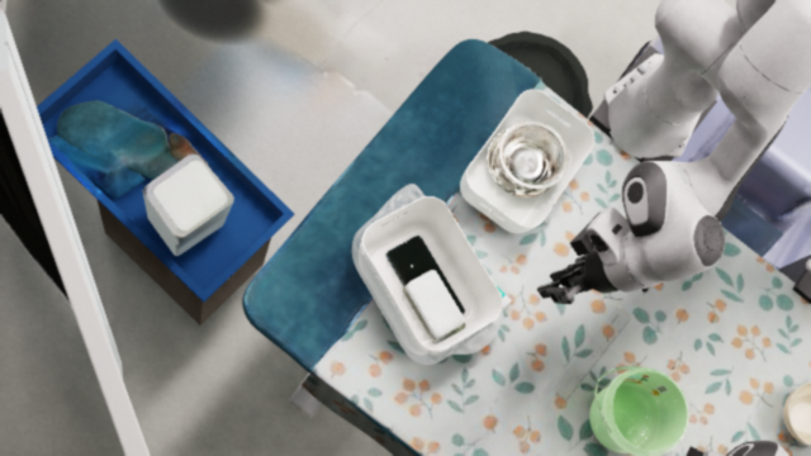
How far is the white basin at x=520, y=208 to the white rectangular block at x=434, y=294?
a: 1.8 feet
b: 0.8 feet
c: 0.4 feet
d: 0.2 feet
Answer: b
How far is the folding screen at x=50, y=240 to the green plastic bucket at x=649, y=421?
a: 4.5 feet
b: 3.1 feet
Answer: a
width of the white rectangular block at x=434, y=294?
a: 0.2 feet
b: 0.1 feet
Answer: a
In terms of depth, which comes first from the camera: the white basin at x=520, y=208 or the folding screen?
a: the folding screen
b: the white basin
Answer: a
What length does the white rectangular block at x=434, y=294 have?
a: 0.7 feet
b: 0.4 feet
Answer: b
